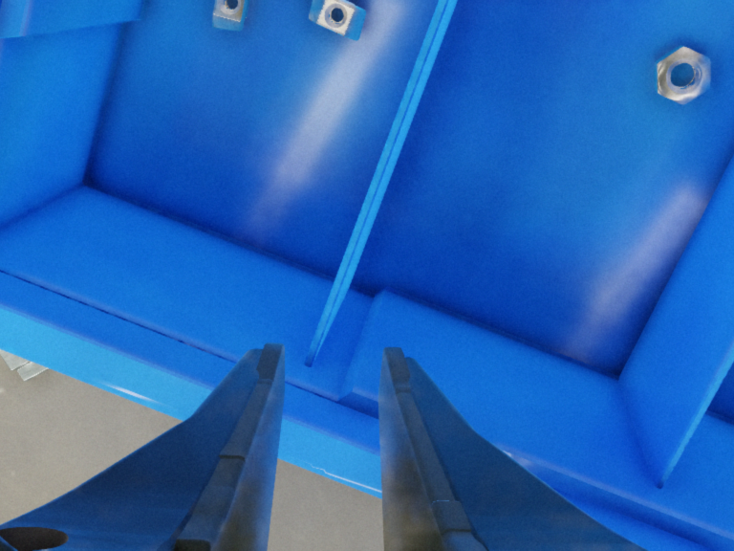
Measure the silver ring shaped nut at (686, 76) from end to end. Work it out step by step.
True size ≈ 1.5 cm
Edge pixels: (654, 62), (710, 87)
Size in the image = √((710 − 654)² + (87 − 62)²) = 61 px
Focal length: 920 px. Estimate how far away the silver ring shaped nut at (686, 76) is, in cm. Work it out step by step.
Depth = focal length × true size ÷ size in the image = 920 × 1.5 ÷ 61 = 22.6 cm
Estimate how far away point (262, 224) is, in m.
0.261
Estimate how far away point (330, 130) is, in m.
0.250
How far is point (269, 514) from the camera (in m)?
0.131
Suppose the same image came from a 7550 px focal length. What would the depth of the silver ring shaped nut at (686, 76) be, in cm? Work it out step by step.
Depth = focal length × true size ÷ size in the image = 7550 × 1.5 ÷ 61 = 185.7 cm
